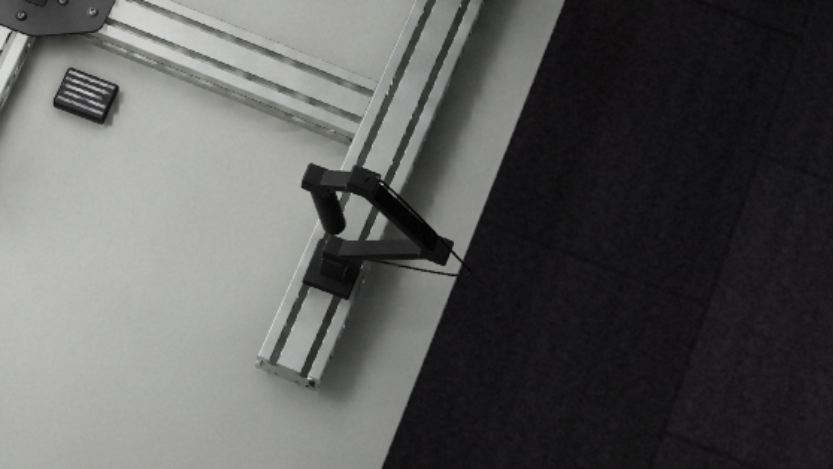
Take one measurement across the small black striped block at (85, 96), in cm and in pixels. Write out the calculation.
Actual span ~ 7.0 cm
Endpoints: (59, 86), (112, 106)
Apparent span = sqrt((112 - 59)**2 + (106 - 86)**2) = 57 px
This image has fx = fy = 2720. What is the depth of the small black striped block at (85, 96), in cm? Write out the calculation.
Depth = focal length * actual span / apparent span = 2720 * 7.0 / 57 = 334.0 cm
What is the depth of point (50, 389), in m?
3.239
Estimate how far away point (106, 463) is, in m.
3.209
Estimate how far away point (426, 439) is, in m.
4.043
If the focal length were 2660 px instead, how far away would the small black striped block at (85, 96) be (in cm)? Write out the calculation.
Depth = focal length * actual span / apparent span = 2660 * 7.0 / 57 = 326.7 cm
